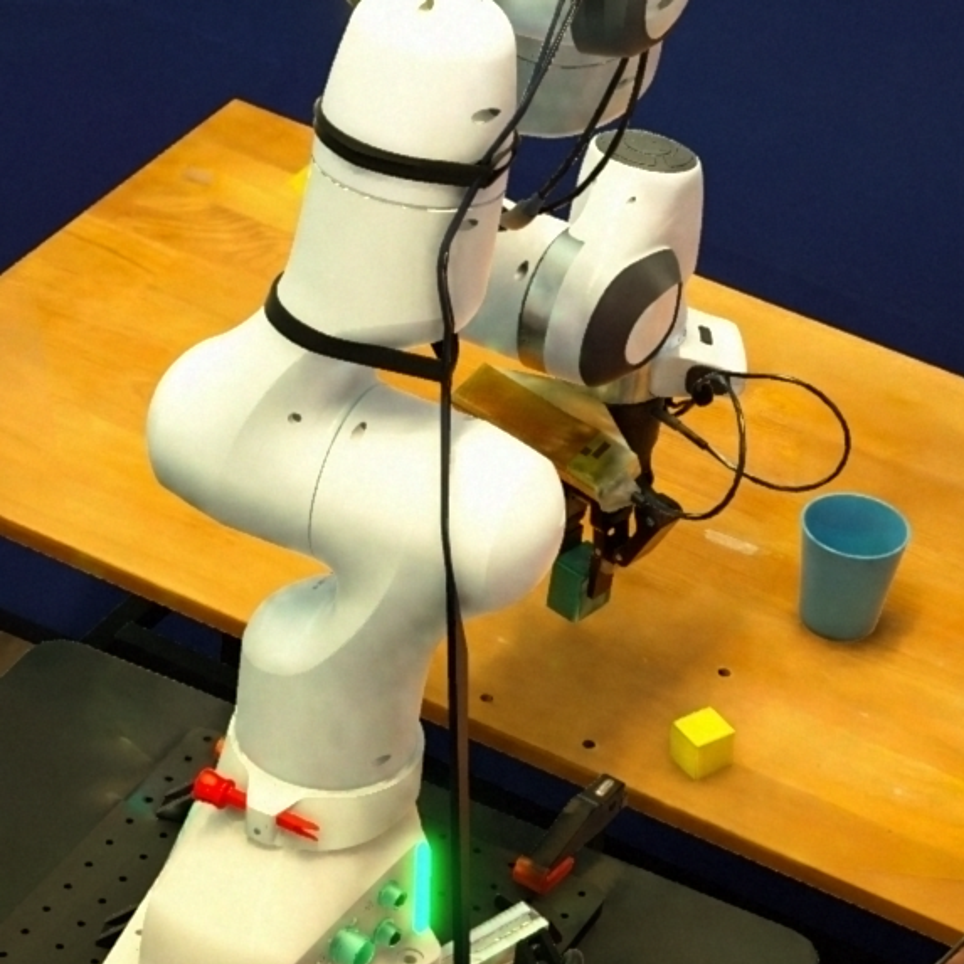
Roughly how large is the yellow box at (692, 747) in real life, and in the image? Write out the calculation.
True size ≈ 4.7 cm
Endpoints: (670, 757), (733, 730)
Apparent size = √((733 - 670)² + (757 - 730)²) = 69 px
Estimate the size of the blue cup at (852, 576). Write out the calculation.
True size ≈ 10.5 cm
Endpoints: (850, 642), (856, 494)
Apparent size = √((856 - 850)² + (642 - 494)²) = 148 px
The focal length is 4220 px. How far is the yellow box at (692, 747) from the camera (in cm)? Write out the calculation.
Depth = focal length × true size / apparent size = 4220 × 4.7 / 69 = 287.4 cm
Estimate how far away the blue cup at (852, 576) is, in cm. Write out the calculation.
Depth = focal length × true size / apparent size = 4220 × 10.5 / 148 = 299.4 cm
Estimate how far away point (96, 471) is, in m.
3.064
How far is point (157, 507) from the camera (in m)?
3.038
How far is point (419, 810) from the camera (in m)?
2.801
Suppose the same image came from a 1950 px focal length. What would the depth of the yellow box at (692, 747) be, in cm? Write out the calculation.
Depth = focal length × true size / apparent size = 1950 × 4.7 / 69 = 132.8 cm
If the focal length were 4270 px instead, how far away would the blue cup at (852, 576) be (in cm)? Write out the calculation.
Depth = focal length × true size / apparent size = 4270 × 10.5 / 148 = 302.9 cm
